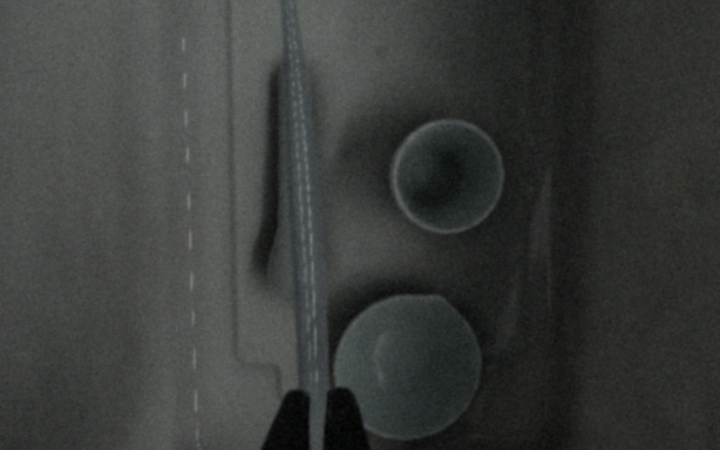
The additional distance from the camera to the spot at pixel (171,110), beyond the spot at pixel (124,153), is 4.0 cm.
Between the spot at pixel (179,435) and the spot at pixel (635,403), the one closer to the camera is the spot at pixel (635,403).
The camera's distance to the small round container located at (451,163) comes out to 21.6 cm.
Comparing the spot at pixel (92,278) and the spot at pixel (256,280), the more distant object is the spot at pixel (256,280).
